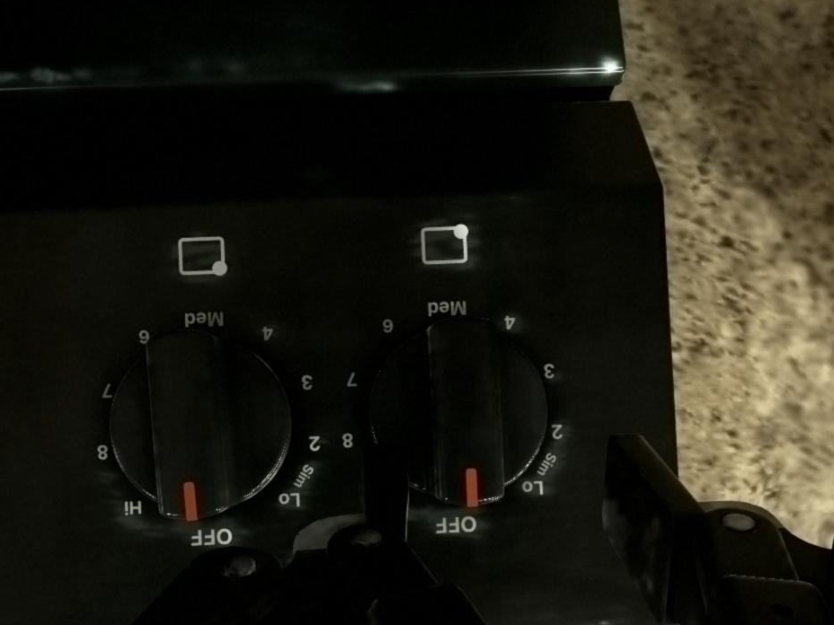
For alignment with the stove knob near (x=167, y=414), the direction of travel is left.
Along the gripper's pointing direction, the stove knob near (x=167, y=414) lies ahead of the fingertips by 4.2 centimetres.
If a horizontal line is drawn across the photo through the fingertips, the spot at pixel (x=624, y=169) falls above it.
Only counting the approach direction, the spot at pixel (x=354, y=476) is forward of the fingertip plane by 6.8 centimetres.
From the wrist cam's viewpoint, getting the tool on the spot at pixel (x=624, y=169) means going up.
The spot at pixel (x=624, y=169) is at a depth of 25.6 centimetres.
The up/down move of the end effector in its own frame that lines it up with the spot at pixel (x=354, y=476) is 3.0 centimetres down.
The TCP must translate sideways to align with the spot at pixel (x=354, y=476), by 3.0 centimetres to the left.
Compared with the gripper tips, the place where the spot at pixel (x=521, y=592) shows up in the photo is lower.
